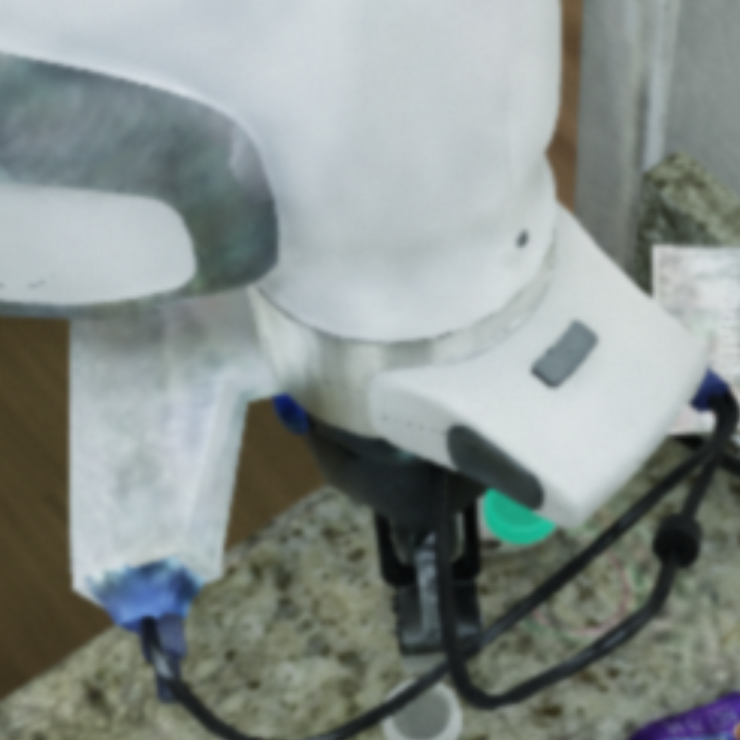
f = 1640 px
**Quick one: pixel (x=659, y=533) or pixel (x=55, y=161), which is farther out from the camera?**
Pixel (x=659, y=533)

**Range to pixel (x=373, y=276), in inches?**
16.2 inches

**How far off is pixel (x=508, y=225) from whoever took this picture, in inches?**
16.3 inches

**Need the closer of pixel (x=376, y=70) and pixel (x=55, y=599) to the camera.**
Pixel (x=376, y=70)

